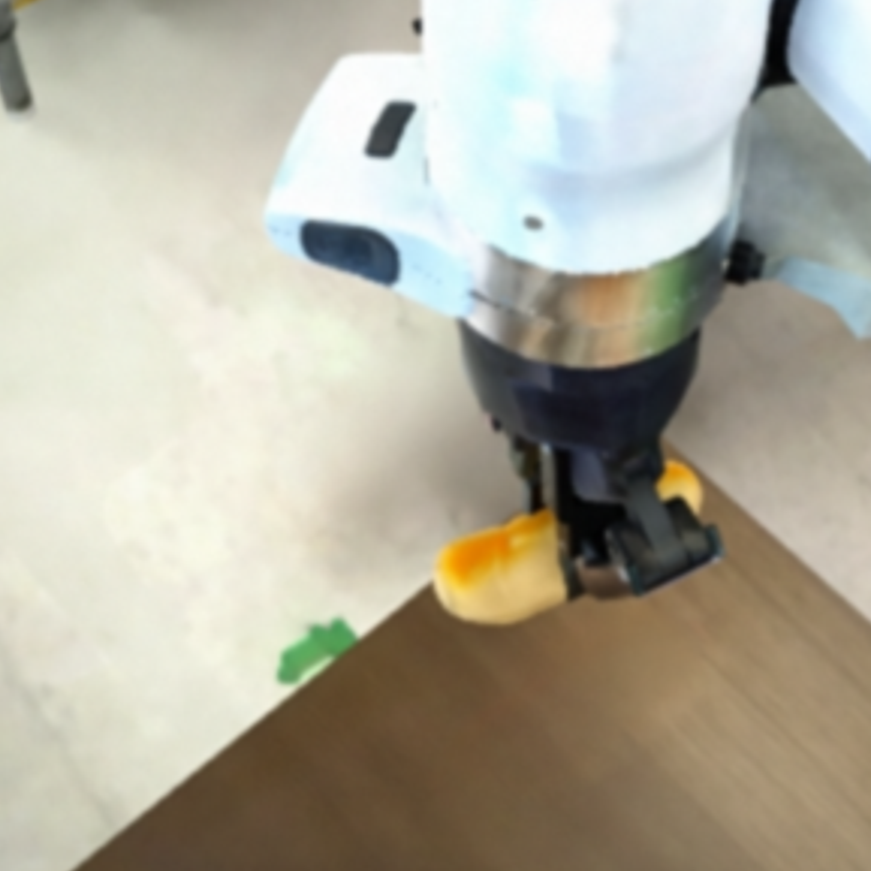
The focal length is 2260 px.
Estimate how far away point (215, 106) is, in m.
1.99
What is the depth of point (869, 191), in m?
0.68
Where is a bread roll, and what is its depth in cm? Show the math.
Location: (516, 574)
Edges: (440, 596), (556, 555)
Apparent span = √((556 - 440)² + (596 - 555)²) = 123 px
True span ≈ 4.2 cm
Depth = focal length × true span / apparent span = 2260 × 4.2 / 123 = 77.2 cm
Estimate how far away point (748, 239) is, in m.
0.66
